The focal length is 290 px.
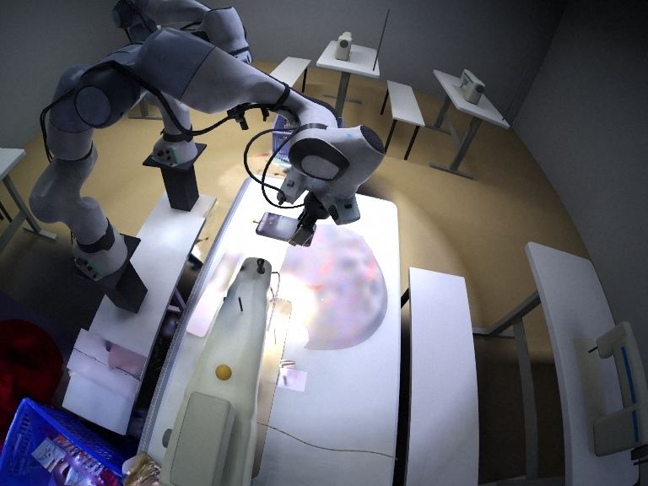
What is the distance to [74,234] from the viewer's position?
1.892 feet

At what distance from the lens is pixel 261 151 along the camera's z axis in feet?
8.01

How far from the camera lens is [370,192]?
2.30 meters

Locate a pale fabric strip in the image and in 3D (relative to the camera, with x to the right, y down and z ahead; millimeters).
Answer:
[216,284], at (-298, 116, 769)

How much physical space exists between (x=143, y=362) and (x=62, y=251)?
1.42 metres

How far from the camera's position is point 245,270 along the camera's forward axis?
55.7 centimetres

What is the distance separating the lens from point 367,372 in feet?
2.24

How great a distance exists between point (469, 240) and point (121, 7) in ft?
8.24

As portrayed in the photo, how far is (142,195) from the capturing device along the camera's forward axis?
1.92 m

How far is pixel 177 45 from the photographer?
0.33 m

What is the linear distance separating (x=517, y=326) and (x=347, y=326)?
4.122ft

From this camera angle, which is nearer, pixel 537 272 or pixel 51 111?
pixel 51 111

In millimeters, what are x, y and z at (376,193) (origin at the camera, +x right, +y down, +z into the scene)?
(424, -397, 2302)

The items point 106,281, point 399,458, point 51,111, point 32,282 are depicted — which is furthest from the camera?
point 32,282

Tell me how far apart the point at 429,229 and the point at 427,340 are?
4.044ft

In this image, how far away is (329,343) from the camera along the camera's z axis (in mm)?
714

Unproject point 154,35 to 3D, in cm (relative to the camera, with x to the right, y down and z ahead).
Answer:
(-25.5, -31.4, 31.0)

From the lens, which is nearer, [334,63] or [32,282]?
[32,282]
